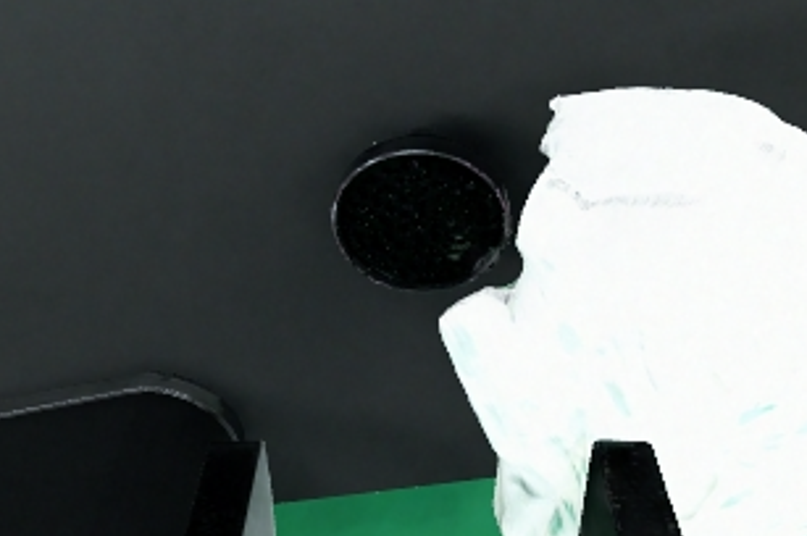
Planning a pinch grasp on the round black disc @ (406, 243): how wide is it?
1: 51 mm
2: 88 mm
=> 2
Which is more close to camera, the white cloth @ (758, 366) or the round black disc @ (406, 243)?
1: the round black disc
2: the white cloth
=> 2
